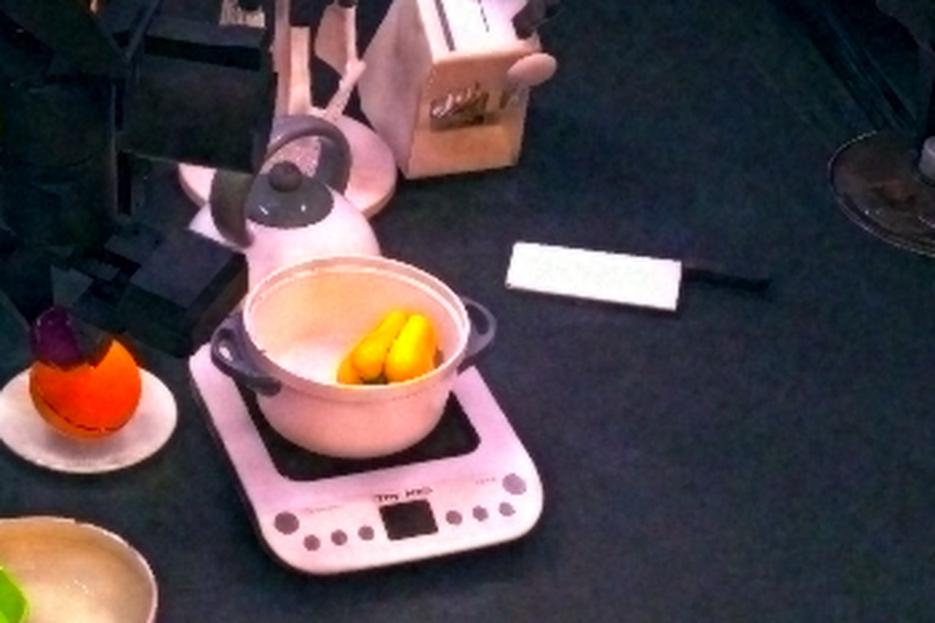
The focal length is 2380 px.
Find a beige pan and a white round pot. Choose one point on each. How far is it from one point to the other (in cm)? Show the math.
Beige pan: pixel (84, 594), depth ≈ 121.0 cm
White round pot: pixel (305, 314), depth ≈ 131.3 cm
Difference in the image plane ≈ 18.3 cm
Depth difference = 131.3 - 121.0 = 10.3 cm
Straight-line distance = √(difference in the image plane² + depth difference²) = √(18.3² + 10.3²) = 21.0 cm
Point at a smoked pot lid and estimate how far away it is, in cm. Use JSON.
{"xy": [866, 172], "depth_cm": 126.0}
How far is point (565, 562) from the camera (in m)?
1.258
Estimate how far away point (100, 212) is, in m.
1.136
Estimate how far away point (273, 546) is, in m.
1.213
